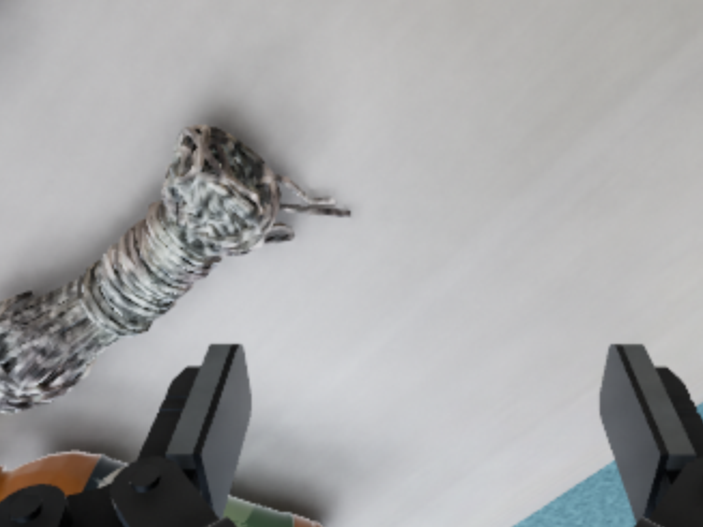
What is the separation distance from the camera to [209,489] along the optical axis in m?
0.134

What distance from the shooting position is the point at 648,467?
0.128 meters

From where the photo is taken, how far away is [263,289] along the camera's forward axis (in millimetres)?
318

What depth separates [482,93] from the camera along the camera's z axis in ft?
0.874

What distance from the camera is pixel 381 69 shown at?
0.265 metres

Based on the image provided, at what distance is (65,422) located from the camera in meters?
0.368

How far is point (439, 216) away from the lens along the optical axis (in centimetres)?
29.4

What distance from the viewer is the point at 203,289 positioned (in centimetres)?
32.1

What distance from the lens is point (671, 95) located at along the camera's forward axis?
0.261 metres
